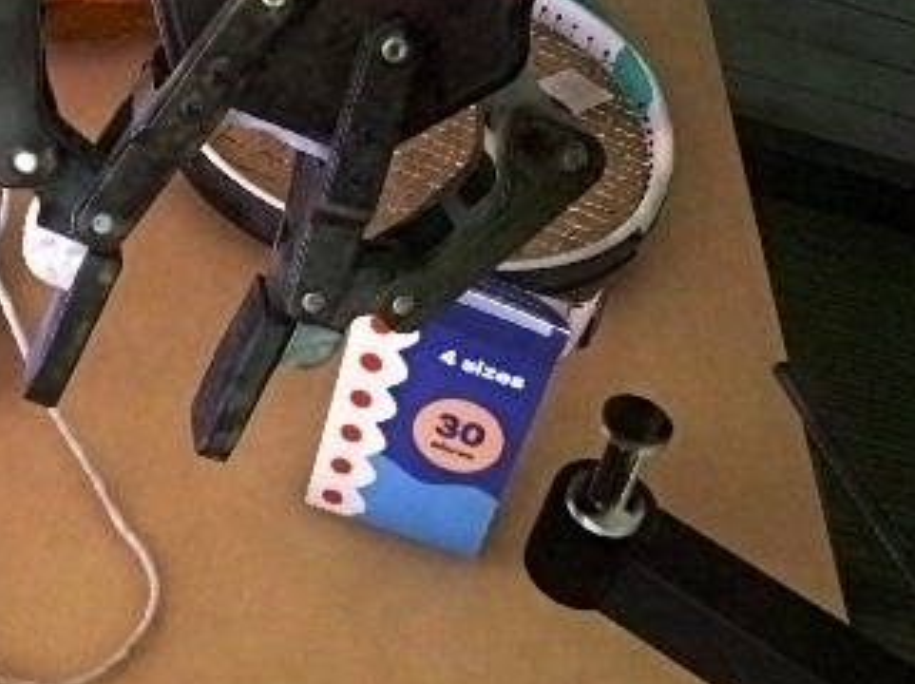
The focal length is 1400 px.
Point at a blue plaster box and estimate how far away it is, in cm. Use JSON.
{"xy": [434, 423], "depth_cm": 49.4}
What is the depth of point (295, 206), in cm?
29.9
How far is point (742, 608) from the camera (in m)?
0.309
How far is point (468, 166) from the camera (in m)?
0.312
